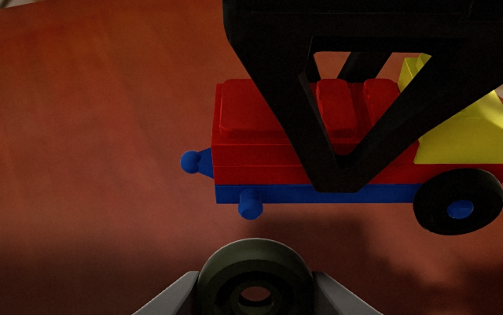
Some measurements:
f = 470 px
(1) Whether the black wheel at pixel 475,191 is to the gripper's right.
Solution: yes
(2) The black wheel at pixel 475,191: how far in front of the fingers, along the direction the hand points?
Solution: Approx. 1.4 inches.
(3) If I want the jaws centered on the black wheel at pixel 475,191 vertically in the wrist view, how far up or down do I go?
Solution: Go 0.5 inches up.
